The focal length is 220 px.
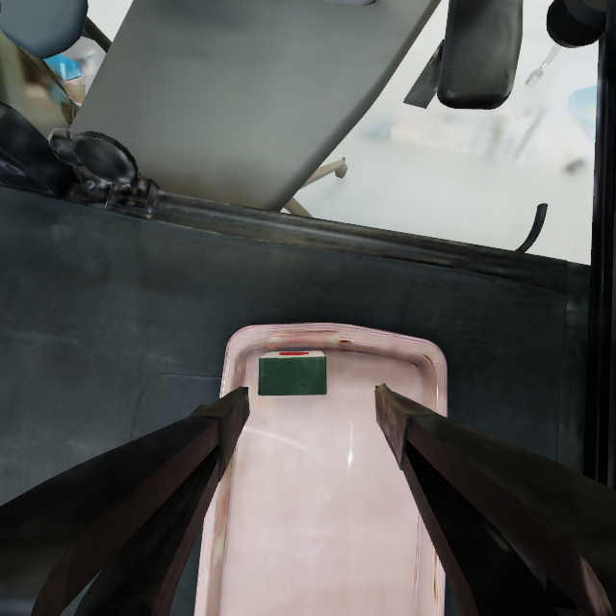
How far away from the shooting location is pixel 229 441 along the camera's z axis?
8.8 cm

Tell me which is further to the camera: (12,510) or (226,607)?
(226,607)

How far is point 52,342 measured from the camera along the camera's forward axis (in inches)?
6.28

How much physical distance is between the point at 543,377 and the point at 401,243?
14.2cm

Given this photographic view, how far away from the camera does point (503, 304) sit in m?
0.169

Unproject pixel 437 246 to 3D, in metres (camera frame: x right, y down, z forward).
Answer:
(0.100, -0.047, 0.173)

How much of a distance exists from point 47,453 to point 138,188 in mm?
195

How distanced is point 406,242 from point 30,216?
28.6 cm

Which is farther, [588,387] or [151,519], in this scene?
[588,387]

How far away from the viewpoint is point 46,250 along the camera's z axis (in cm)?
16.6

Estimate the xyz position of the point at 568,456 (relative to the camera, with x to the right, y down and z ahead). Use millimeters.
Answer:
(186, 106, 160)

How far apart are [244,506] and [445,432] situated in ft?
0.492

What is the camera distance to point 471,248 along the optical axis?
0.570ft

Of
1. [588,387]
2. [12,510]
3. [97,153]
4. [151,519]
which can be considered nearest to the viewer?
[12,510]

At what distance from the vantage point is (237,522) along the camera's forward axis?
0.148 metres

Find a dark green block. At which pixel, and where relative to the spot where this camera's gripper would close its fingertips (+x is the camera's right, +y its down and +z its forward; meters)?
(314, 382), offset (0.002, -0.002, 0.009)

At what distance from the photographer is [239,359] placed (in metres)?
0.151

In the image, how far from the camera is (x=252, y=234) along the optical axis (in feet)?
0.563
